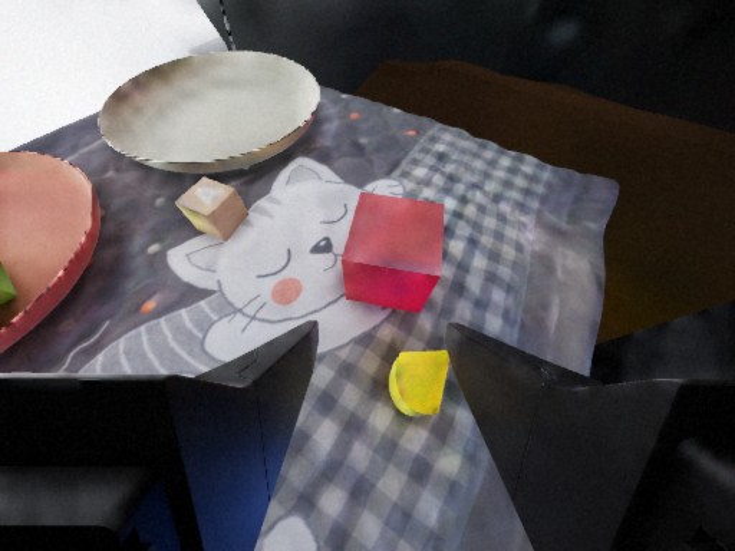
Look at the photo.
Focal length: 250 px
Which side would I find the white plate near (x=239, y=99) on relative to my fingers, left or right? left
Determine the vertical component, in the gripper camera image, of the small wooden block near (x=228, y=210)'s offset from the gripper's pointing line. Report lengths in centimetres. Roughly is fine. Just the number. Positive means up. 5
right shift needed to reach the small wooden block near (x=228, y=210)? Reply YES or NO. NO.
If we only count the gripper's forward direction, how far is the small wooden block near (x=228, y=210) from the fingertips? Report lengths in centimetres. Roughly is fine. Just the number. 9
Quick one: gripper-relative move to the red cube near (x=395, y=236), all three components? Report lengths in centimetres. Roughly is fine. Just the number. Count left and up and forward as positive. -1, 4, 4
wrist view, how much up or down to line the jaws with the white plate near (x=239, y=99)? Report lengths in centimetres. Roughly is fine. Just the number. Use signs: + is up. 16
